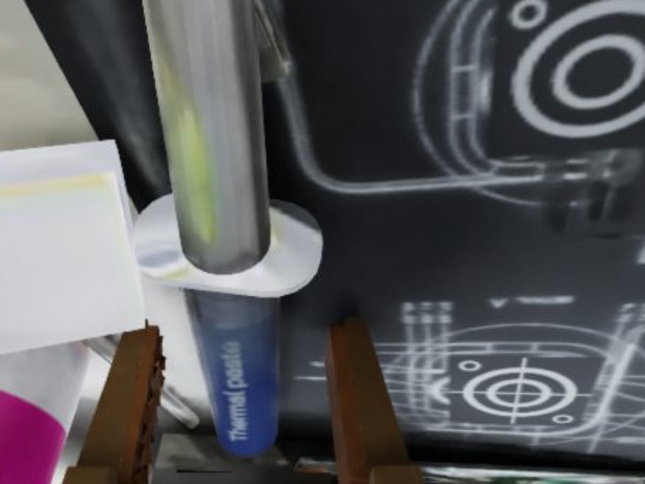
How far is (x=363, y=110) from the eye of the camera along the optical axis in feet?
0.28

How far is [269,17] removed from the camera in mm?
73

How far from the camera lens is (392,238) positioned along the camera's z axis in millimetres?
106

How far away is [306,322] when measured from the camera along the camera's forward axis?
0.421 feet

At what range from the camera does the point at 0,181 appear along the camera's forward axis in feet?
0.24

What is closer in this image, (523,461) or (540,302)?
(540,302)

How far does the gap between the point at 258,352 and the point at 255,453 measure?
5.4cm

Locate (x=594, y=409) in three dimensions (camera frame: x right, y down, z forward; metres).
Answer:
(0.063, 0.039, 0.146)

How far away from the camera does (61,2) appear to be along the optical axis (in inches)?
2.98

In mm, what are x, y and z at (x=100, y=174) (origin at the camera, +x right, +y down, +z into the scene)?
(-29, -9, 75)

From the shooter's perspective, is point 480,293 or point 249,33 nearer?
point 249,33

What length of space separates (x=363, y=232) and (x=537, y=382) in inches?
2.44

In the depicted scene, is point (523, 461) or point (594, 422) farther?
point (523, 461)

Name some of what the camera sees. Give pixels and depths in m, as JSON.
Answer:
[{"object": "thermal paste syringe", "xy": [225, 161], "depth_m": 0.071}]

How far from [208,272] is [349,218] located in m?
0.03

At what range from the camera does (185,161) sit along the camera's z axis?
72mm

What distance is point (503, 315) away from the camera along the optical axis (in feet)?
0.40

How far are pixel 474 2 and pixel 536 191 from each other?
0.03 metres
